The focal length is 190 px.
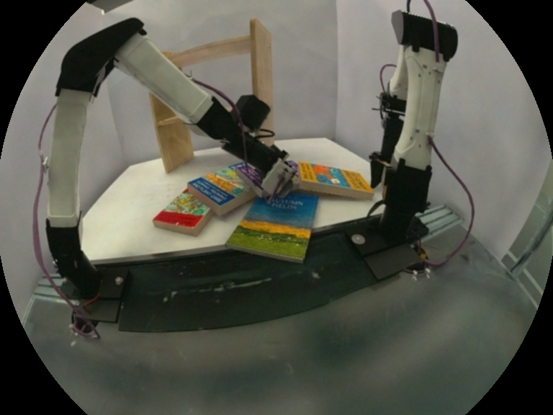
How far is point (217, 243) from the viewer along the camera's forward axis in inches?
14.13

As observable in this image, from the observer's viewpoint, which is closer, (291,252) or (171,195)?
(291,252)

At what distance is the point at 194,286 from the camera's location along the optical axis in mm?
272

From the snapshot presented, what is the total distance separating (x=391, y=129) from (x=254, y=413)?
1.974 feet

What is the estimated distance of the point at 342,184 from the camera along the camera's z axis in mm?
465

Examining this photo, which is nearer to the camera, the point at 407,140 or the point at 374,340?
the point at 374,340

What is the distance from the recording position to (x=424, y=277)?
0.833 ft

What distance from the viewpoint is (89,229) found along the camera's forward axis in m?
0.38

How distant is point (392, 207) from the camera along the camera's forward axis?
0.995ft

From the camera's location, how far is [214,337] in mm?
204

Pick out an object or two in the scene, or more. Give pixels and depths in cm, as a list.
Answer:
- red book [184, 207]: 42.3 cm
- blue book [212, 194]: 41.7 cm

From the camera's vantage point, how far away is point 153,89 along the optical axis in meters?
0.21

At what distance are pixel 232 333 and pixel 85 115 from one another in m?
0.36

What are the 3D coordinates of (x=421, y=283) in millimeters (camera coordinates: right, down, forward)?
(245, 129, 245)

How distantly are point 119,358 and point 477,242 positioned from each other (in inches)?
29.63

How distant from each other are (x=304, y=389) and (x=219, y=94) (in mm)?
434

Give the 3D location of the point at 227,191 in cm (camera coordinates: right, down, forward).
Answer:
(-11.2, -3.7, 43.6)

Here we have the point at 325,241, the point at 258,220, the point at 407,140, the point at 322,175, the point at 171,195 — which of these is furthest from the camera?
the point at 171,195
